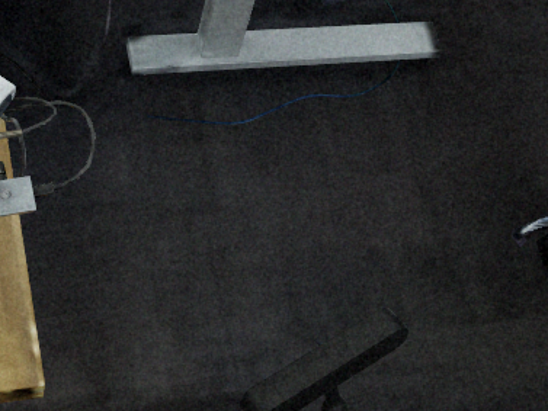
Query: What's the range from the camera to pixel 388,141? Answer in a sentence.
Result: The range from the camera to pixel 388,141 is 9.6 feet.
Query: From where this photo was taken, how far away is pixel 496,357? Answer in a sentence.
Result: In camera coordinates, pixel 496,357 has a depth of 8.9 feet.
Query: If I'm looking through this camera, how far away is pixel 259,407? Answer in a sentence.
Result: The depth of pixel 259,407 is 4.2 feet.
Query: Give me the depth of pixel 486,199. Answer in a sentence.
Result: Pixel 486,199 is at a depth of 9.5 feet.
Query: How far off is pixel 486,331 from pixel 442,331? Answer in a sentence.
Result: As the crow flies, pixel 442,331 to pixel 486,331 is 0.3 feet.
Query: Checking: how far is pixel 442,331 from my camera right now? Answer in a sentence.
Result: The distance between the lens and pixel 442,331 is 9.0 feet.
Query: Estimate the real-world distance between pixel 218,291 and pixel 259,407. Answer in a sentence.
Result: The actual distance between pixel 218,291 and pixel 259,407 is close to 4.7 feet.
